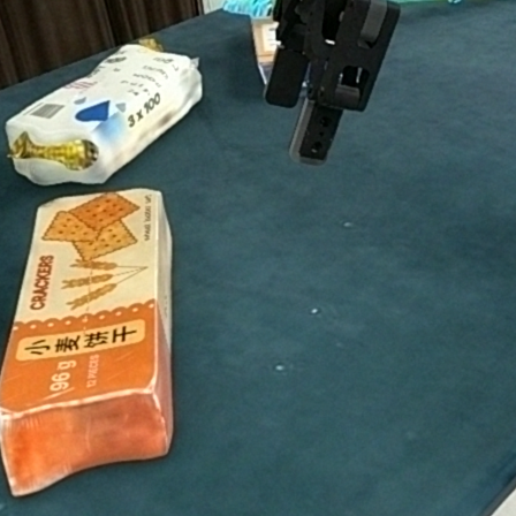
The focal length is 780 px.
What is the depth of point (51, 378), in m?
0.429
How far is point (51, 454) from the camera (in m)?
0.425
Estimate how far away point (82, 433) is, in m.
0.423
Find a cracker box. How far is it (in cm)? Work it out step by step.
Pixel: (112, 331)
Edge pixels: (9, 343), (170, 342)
Span in pixels = sqrt((170 - 9)^2 + (343 - 342)^2) = 161 px
Actual span ≈ 9.2 cm
Distance from the camera = focal length * actual span / span in pixels = 780 * 9.2 / 161 = 44.6 cm
